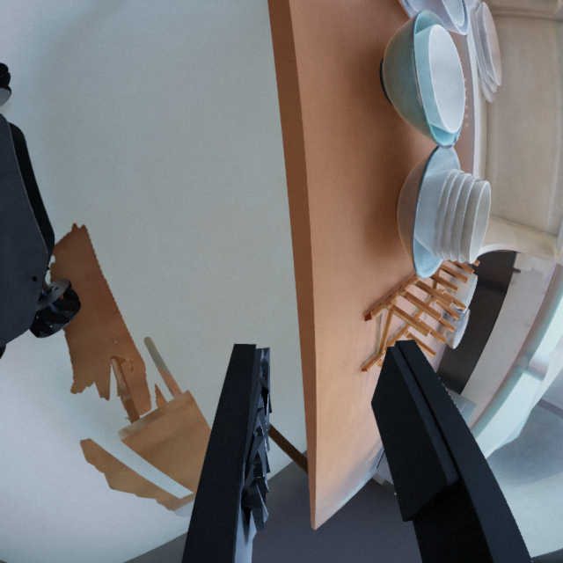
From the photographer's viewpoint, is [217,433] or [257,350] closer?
[217,433]

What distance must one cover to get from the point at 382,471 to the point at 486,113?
1315 millimetres

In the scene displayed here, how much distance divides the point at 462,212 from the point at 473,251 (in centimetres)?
8.7

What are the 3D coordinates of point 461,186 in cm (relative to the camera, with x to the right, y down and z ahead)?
(18.4, -9.7, 23.0)

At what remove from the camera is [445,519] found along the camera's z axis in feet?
0.116

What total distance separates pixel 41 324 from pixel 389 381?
2.565ft

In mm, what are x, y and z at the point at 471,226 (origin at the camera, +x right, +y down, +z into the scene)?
(187, -54, 225)

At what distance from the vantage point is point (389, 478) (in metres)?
0.919

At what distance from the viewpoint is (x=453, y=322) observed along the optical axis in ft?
2.066

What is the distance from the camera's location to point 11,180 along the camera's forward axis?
0.304 metres

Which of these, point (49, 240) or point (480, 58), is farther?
point (49, 240)

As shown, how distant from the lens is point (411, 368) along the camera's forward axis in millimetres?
66

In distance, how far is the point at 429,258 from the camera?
33.6cm

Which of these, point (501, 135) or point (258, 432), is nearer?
point (258, 432)

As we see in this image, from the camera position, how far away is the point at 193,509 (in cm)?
3.4

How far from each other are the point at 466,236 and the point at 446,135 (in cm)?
11.7

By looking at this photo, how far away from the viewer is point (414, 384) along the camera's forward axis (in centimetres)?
6.1
